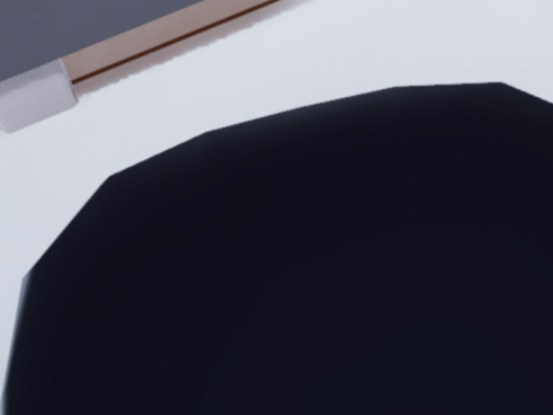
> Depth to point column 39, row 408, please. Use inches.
7.1
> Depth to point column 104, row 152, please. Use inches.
11.1
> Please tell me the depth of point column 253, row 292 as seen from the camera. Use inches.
7.1
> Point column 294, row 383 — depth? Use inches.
6.6
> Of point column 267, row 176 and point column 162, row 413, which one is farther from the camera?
point column 267, row 176
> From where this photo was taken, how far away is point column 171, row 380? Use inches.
6.8
